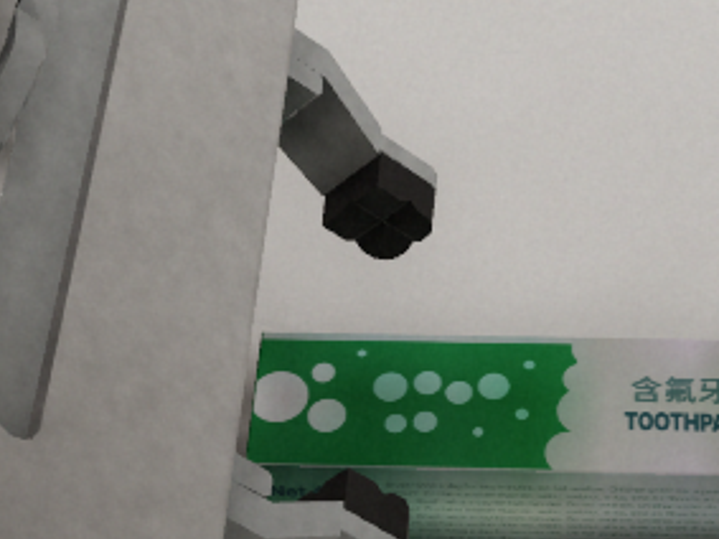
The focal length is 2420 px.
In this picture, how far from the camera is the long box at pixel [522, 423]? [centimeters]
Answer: 47.4 centimetres
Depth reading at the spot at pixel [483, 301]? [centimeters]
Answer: 53.1 centimetres
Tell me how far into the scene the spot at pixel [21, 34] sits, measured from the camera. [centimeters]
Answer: 40.6 centimetres
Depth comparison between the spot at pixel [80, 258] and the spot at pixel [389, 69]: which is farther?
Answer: The spot at pixel [389, 69]
